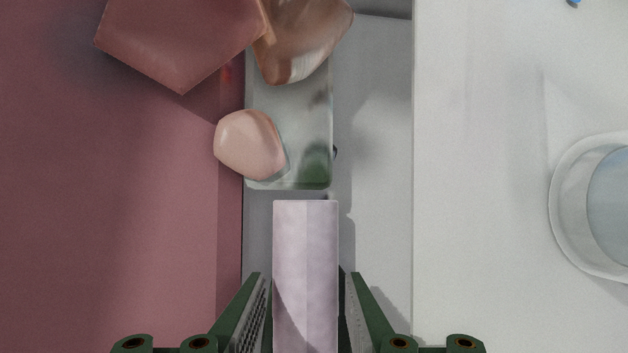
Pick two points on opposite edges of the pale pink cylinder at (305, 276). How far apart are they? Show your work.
Actual span ≈ 3.7 cm
Endpoints: (272, 276), (338, 276)
Apparent span = 338 - 272 = 66 px
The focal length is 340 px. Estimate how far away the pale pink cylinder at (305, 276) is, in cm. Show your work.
Distance from the camera = focal length * actual span / apparent span = 340 * 3.7 / 66 = 19.1 cm
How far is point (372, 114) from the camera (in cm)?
24.3
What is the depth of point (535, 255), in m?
0.159
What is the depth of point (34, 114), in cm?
15.7
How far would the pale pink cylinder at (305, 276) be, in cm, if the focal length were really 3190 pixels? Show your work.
Distance from the camera = focal length * actual span / apparent span = 3190 * 3.7 / 66 = 178.8 cm
